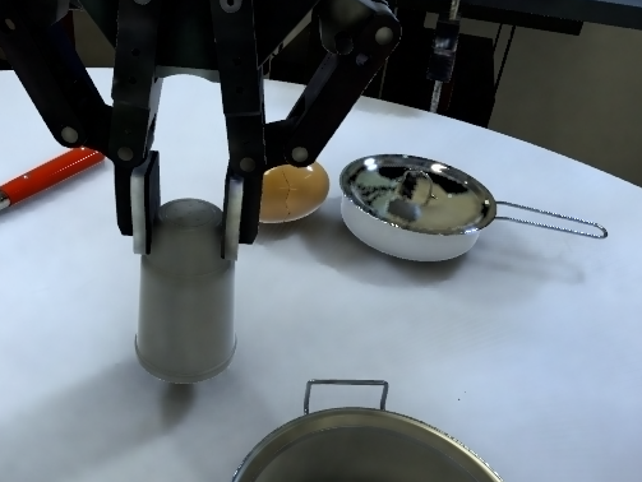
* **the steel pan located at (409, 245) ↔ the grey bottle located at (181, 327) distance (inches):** 7
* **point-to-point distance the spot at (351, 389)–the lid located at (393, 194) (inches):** 6
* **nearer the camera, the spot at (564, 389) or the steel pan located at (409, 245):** spot at (564, 389)
